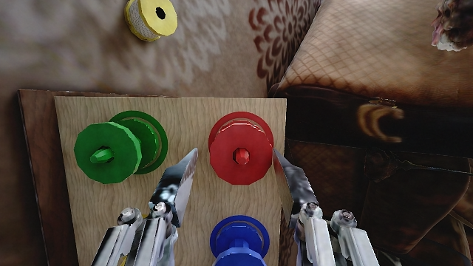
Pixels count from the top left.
Gripper needs to face the full yellow spool at (153, 23). What's the shift across and up/down?
a. 0.093 meters right, 0.092 meters down b. 0.093 meters left, 0.092 meters down c. 0.093 meters right, 0.092 meters up d. 0.093 meters left, 0.092 meters up
d. 0.093 meters left, 0.092 meters up
How far above or below the gripper's pointing line does the spot at pixel (61, 185) sit in the in-hand camera?
a. 0.046 meters up b. 0.046 meters down
b. 0.046 meters down
fingertips to the spot at pixel (321, 64), forward component along the tool axis only?
a. 0.220 meters b. 0.139 meters c. 0.088 meters d. 0.348 meters
d. 0.348 meters
How far forward is the full yellow spool at (153, 23), measured from the fingertips along where the gripper points?
a. 0.225 meters b. 0.433 meters c. 0.117 meters d. 0.061 meters
c. 0.117 meters
